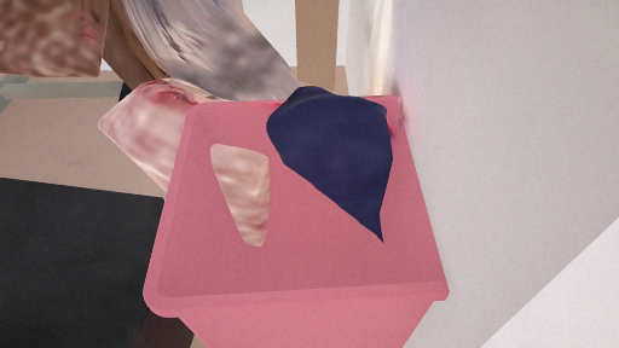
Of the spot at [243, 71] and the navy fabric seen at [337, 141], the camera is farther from the spot at [243, 71].
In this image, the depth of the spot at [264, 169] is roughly 25.5 inches.
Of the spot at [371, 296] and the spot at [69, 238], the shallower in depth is the spot at [371, 296].
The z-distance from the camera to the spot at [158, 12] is 21.8 inches.
